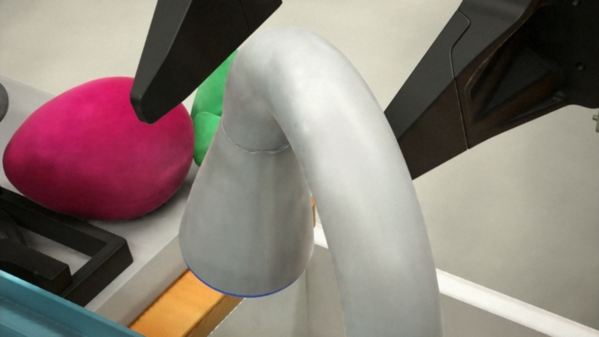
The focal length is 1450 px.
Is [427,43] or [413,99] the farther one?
[427,43]

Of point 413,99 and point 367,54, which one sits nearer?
point 413,99

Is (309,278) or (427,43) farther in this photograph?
(427,43)

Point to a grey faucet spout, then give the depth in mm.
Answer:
[305, 121], 292 mm

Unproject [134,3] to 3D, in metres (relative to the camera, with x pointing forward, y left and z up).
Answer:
(1.854, 0.211, 0.212)

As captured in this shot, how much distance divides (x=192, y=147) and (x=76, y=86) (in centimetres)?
5.2

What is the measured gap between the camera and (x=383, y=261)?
0.926ft

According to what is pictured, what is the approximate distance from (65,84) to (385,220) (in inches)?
57.70

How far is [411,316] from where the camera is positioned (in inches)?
11.23

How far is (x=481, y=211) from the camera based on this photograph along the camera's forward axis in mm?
1497

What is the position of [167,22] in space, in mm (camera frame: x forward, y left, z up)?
(381, 35, 38)

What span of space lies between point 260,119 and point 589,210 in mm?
1195

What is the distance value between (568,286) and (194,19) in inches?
42.07

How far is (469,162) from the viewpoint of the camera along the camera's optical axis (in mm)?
1562

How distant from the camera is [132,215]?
0.575 m

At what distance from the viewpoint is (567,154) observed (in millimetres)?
1566

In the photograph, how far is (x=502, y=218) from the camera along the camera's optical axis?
1.487 m

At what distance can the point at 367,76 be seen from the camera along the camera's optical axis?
66.91 inches
